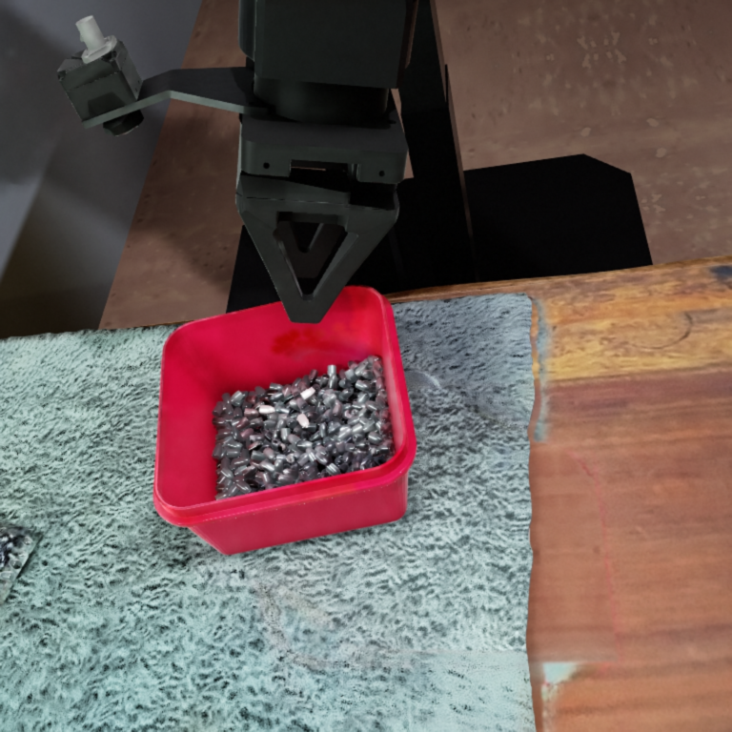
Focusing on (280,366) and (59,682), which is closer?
(59,682)

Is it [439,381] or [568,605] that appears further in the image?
[439,381]

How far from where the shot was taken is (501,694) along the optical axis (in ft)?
1.149

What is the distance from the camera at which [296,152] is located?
33.5 cm

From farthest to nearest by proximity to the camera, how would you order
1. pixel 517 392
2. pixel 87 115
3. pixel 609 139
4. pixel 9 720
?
pixel 609 139 > pixel 517 392 > pixel 9 720 > pixel 87 115

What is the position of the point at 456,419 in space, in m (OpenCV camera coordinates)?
(0.045, 0.027, 0.441)

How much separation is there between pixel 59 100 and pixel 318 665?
1.500 meters

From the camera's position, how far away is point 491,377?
455 millimetres

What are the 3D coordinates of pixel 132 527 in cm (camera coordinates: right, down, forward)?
(-11.7, 8.1, 43.9)

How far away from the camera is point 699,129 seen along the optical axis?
169.1cm

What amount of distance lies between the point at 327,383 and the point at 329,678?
0.152 meters

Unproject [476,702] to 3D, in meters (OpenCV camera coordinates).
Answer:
(0.044, 0.135, 0.351)

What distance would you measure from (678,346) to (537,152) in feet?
4.510

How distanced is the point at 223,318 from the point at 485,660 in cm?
20.5

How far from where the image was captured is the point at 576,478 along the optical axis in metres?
0.412

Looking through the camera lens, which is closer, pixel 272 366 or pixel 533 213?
pixel 272 366

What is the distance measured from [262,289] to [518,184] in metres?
0.420

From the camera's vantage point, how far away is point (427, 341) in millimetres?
480

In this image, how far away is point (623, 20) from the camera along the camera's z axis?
6.482 feet

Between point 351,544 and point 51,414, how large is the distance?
20.5 centimetres

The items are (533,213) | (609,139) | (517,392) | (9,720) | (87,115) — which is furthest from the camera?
(609,139)

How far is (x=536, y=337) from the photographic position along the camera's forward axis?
1.550ft

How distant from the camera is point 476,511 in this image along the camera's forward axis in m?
0.406
